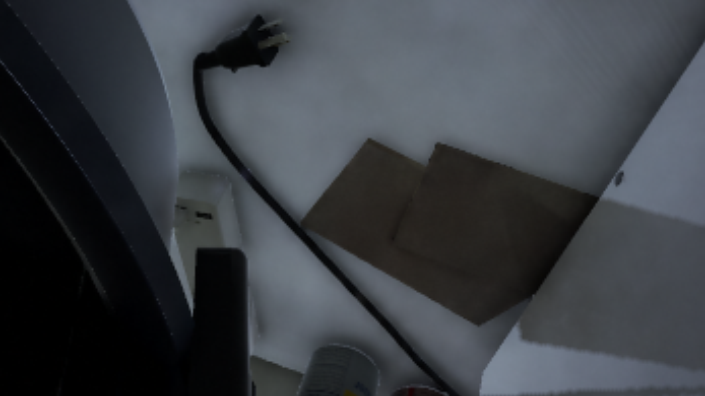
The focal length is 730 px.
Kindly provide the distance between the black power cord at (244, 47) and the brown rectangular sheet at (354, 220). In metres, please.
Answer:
0.17 metres
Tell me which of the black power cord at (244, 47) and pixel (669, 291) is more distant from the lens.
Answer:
the black power cord at (244, 47)
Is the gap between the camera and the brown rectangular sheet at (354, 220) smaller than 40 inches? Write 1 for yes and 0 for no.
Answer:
1
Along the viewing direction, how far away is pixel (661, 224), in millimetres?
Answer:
357 millimetres
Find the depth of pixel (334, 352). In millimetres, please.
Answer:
644 millimetres
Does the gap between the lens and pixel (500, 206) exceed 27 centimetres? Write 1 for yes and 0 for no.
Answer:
1
